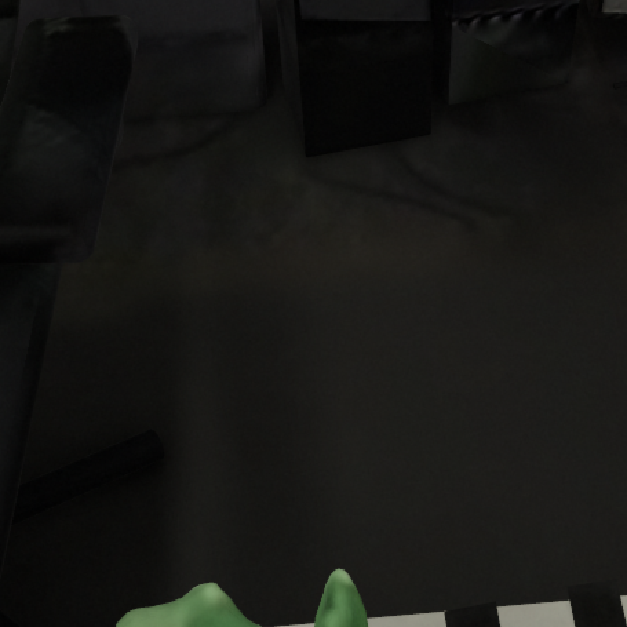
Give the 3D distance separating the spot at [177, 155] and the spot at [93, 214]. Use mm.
1030 millimetres
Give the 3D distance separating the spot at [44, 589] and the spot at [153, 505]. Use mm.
159 millimetres
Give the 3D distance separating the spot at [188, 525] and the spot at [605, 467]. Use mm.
495 millimetres
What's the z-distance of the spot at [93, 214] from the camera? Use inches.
29.0 inches
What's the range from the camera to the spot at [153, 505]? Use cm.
132.6 centimetres
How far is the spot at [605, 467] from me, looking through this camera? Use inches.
52.2 inches
